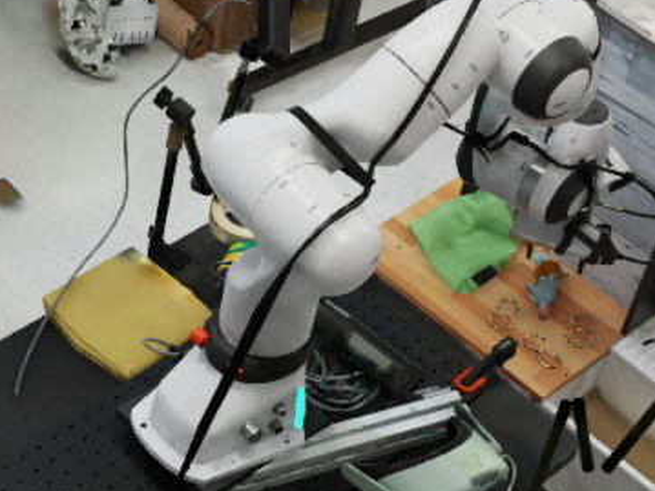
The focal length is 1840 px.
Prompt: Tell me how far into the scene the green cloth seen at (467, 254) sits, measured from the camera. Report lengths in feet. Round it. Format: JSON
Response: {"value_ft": 9}

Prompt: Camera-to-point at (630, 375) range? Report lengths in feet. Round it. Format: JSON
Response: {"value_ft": 9}

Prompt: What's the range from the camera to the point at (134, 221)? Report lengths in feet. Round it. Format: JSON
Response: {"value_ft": 12}

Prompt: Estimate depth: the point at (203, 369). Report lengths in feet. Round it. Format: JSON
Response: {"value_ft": 7}

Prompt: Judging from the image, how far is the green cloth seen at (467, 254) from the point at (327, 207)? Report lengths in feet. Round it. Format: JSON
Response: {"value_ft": 3}

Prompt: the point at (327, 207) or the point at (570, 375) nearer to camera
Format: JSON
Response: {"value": "point at (327, 207)"}

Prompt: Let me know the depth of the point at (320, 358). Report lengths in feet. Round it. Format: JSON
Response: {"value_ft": 8}

